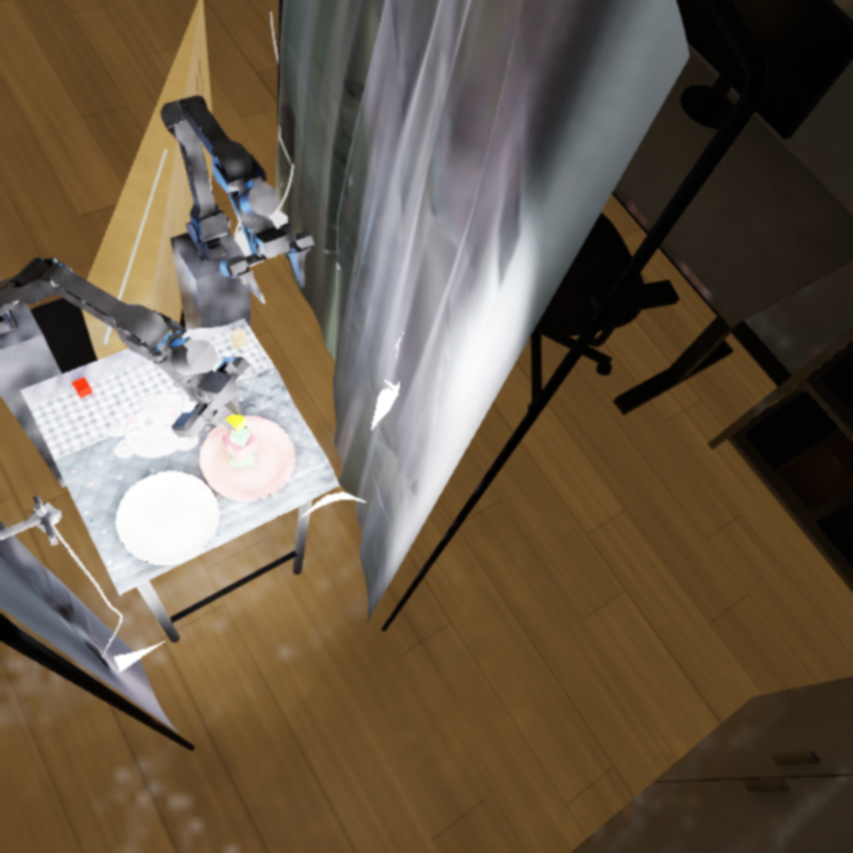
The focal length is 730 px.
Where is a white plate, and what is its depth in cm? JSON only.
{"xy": [171, 527], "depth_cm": 149.2}
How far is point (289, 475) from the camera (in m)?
1.565
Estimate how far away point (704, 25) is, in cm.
233.0
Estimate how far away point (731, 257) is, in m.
2.185
